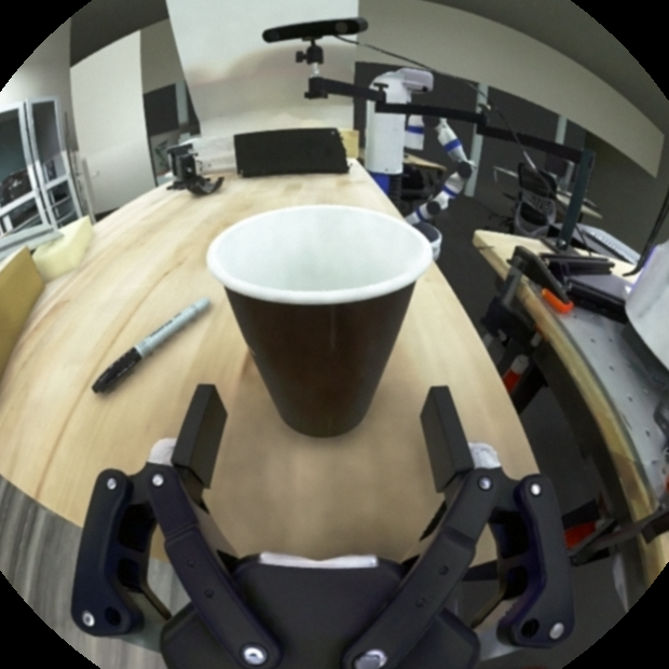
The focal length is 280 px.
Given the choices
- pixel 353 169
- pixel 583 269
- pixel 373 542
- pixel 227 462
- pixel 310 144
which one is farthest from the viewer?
pixel 353 169

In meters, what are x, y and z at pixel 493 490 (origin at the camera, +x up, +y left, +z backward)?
(-0.046, -0.047, -0.065)

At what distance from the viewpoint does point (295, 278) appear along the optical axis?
15.8cm

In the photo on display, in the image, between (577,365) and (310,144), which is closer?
(577,365)

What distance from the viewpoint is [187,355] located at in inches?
7.98

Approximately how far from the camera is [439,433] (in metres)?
0.091

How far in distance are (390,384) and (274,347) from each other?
110mm

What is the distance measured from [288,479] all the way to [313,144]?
33.08 inches

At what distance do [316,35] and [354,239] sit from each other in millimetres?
405

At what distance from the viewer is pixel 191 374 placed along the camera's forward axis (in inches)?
7.41

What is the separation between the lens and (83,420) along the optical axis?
0.147 meters

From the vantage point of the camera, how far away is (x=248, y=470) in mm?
139

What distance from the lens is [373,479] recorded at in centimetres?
13.7

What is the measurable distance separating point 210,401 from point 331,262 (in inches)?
3.88

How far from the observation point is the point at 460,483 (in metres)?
0.074

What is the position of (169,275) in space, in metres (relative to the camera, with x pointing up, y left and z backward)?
(0.072, 0.202, -0.299)

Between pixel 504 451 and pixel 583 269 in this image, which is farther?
pixel 583 269
